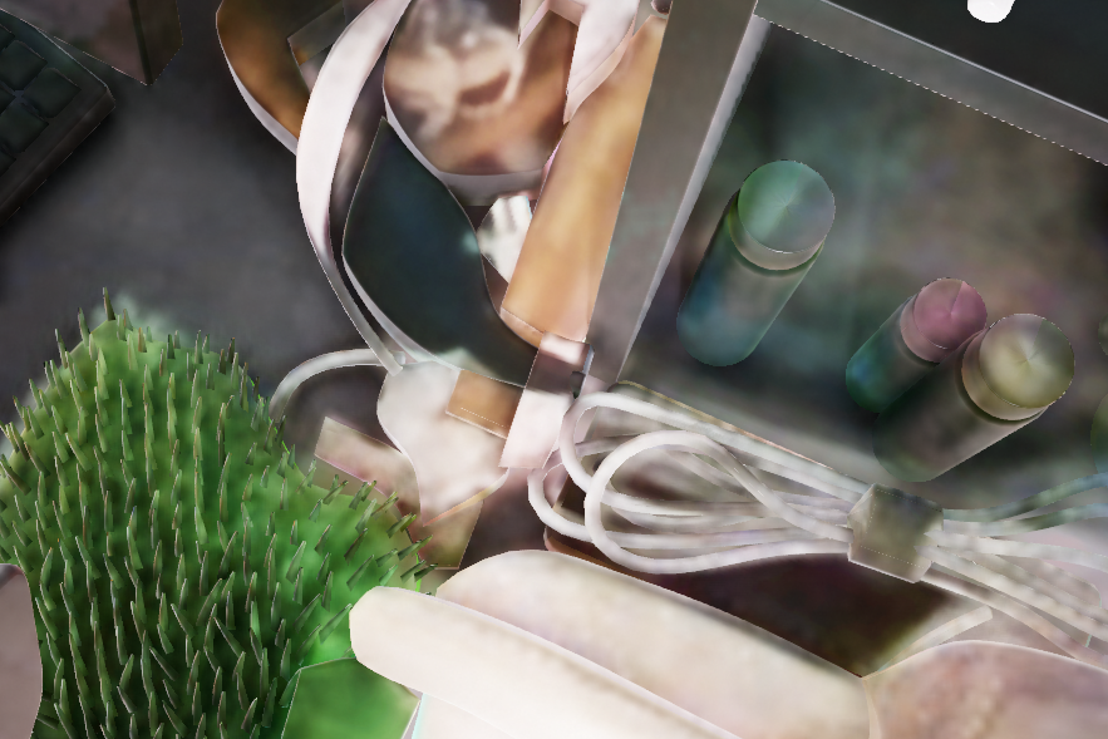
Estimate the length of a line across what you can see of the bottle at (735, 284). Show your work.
True size: about 3.3 cm
Edge pixels: (698, 264), (781, 309)
Apparent size = sqrt((781 - 698)^2 + (309 - 264)^2) = 94 px
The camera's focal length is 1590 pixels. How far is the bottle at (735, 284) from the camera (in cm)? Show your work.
Distance = focal length * true size / apparent size = 1590 * 3.3 / 94 = 55.8 cm
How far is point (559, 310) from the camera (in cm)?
58.1
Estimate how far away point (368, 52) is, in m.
0.577
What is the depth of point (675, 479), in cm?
58.1
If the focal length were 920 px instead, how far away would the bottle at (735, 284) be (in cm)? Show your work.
Distance = focal length * true size / apparent size = 920 * 3.3 / 94 = 32.3 cm
